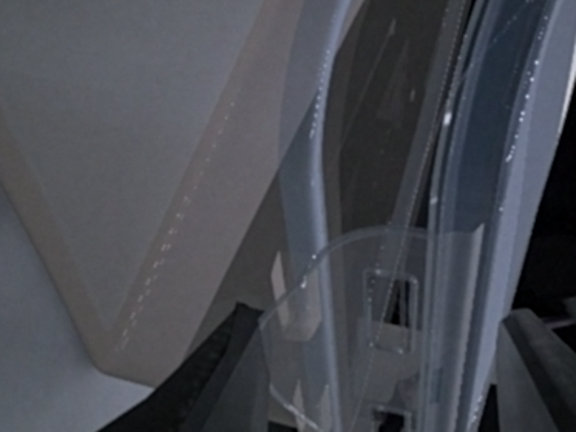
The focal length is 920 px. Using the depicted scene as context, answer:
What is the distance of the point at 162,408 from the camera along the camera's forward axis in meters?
0.106

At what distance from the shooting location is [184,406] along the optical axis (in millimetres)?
106

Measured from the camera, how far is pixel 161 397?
11.0 centimetres

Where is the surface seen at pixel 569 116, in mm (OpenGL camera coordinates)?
(135, 48, -435)

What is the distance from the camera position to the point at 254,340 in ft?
0.430

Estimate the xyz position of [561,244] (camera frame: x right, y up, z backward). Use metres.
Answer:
(0.120, -0.013, -0.401)

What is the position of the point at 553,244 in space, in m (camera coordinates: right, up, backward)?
(0.117, -0.013, -0.403)

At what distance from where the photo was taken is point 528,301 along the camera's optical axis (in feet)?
4.431

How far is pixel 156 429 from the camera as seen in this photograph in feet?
0.329

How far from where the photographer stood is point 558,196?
40.0 centimetres

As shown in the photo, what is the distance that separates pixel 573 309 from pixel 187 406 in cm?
37.9

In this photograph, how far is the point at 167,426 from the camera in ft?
0.332

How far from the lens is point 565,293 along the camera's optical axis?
0.445 m
